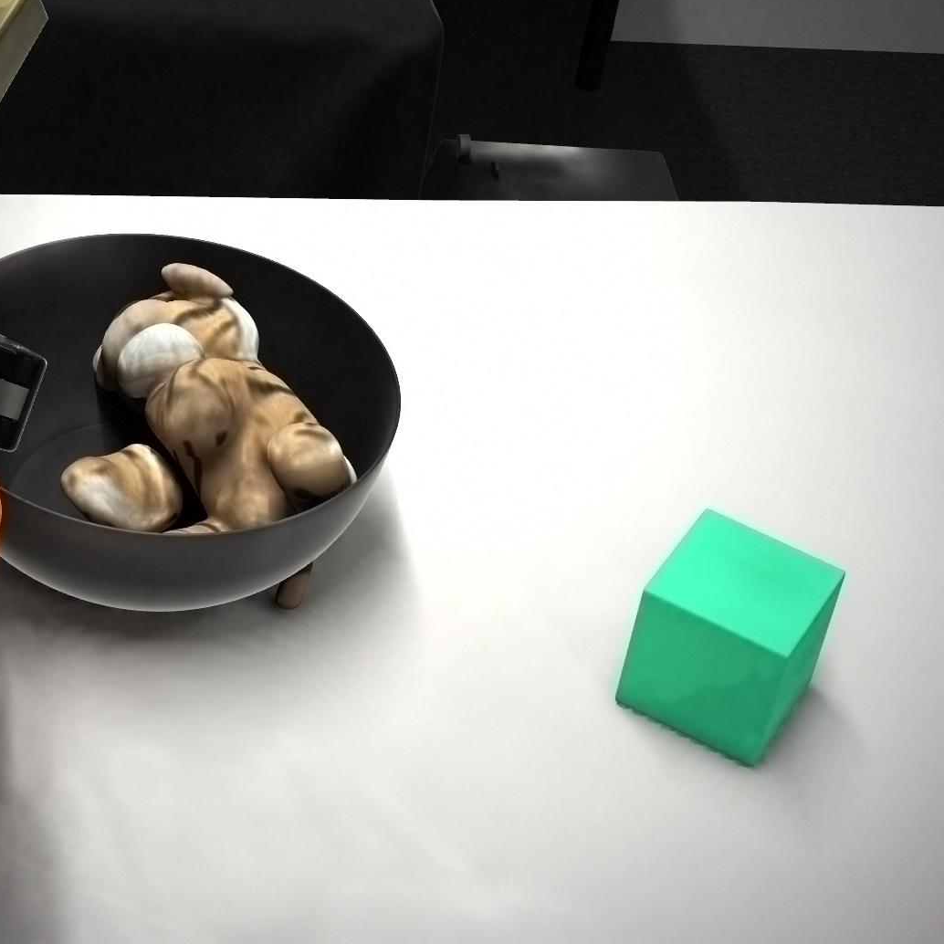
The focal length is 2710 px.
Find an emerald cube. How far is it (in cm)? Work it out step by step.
Position in the image: (719, 654)
Opposite edges: (681, 732), (771, 537)
Apparent size = √((771 − 681)² + (732 − 537)²) = 215 px
Physical size ≈ 7.4 cm
Depth = focal length × physical size / apparent size = 2710 × 7.4 / 215 = 93.3 cm
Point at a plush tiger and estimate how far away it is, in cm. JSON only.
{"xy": [184, 350], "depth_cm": 95.4}
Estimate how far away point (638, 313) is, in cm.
112.4
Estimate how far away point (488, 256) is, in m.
1.143
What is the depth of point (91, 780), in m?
0.877
